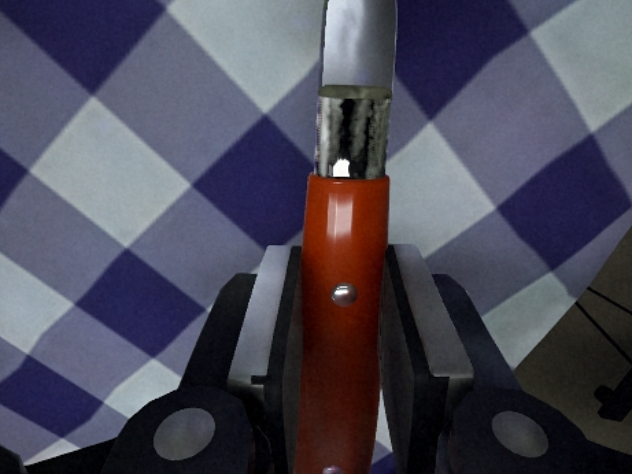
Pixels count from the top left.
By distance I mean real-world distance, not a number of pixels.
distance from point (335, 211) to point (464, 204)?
10.2cm
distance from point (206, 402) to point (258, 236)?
12.1cm
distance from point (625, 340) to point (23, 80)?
144.8cm
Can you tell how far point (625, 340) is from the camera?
110.9cm
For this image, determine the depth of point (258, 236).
15.9cm
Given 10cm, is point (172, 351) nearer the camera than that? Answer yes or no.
no
